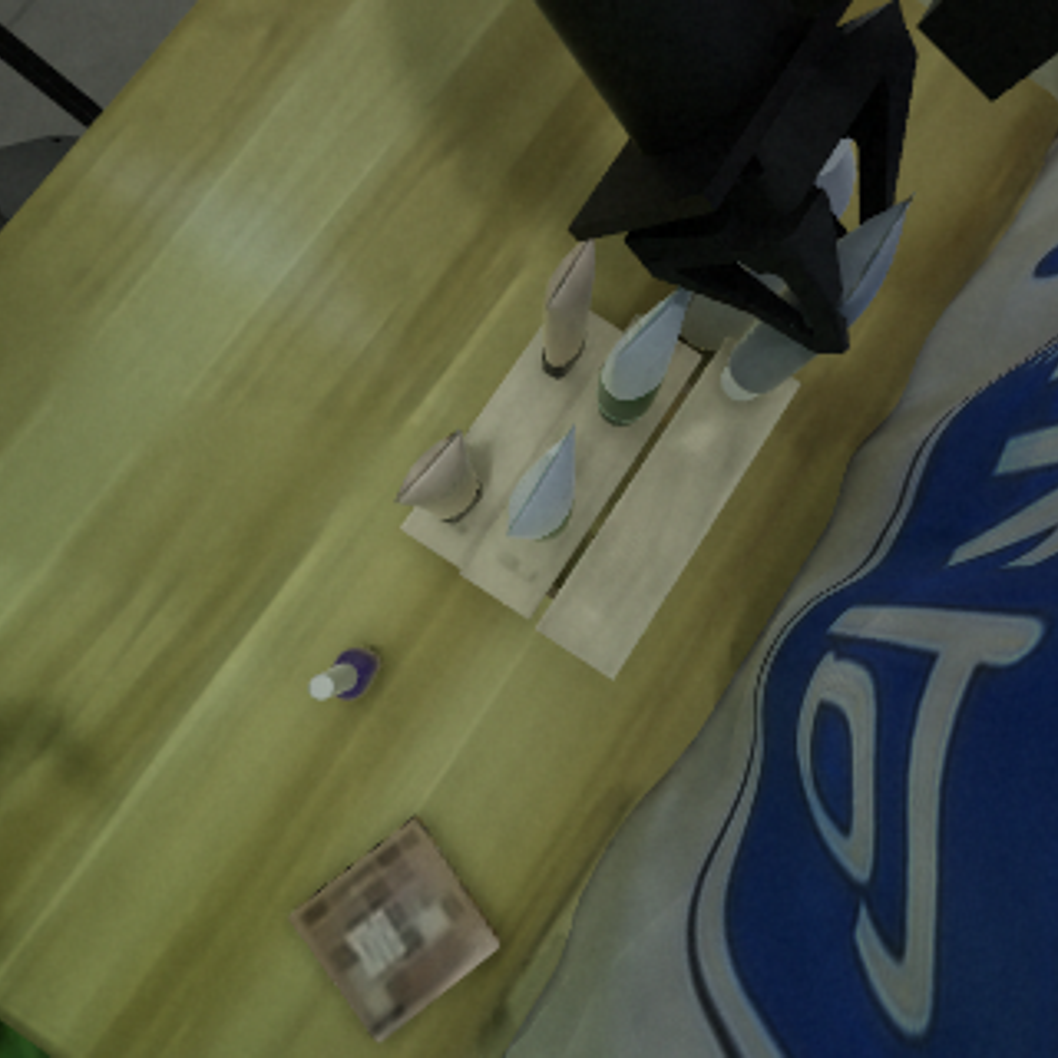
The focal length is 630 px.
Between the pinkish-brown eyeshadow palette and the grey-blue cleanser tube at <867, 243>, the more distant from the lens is the pinkish-brown eyeshadow palette.
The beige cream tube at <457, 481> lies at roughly 317 mm from the camera.
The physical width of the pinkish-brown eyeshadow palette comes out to 102 mm.
